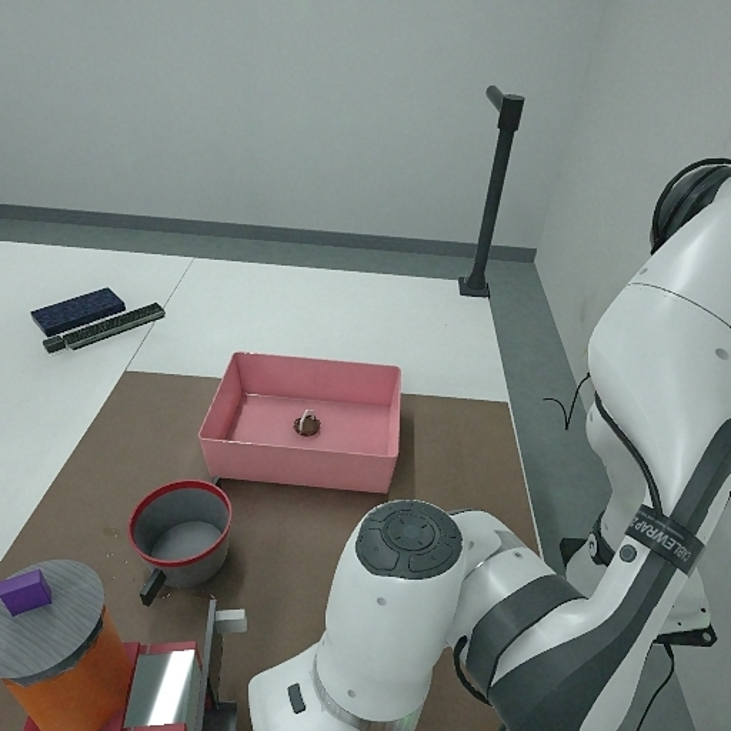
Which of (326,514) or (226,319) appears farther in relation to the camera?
(226,319)

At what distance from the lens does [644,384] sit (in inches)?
15.52

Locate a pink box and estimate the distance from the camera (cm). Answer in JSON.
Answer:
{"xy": [239, 411], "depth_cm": 108.2}

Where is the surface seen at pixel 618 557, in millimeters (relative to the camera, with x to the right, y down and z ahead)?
(167, 127, 372)

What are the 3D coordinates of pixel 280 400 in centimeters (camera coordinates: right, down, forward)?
(-16.8, 6.9, 111.5)

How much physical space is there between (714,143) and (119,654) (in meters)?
1.774

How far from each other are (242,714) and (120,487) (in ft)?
1.381

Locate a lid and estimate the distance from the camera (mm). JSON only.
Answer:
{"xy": [56, 603], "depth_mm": 416}

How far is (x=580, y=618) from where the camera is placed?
1.196 ft

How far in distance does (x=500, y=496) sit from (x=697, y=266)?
2.085 feet

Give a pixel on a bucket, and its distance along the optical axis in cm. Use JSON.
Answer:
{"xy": [166, 538], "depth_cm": 85.6}

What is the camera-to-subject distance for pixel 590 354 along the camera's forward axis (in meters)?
0.445

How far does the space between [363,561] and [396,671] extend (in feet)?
0.251

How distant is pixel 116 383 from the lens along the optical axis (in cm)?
113.5

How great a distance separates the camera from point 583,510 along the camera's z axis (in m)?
1.892

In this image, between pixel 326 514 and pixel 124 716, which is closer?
pixel 124 716

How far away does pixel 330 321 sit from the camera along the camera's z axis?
4.436ft

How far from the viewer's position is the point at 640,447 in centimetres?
39.3

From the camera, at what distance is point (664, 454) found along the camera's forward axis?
1.233 ft

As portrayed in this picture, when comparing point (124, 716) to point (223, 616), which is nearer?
point (124, 716)
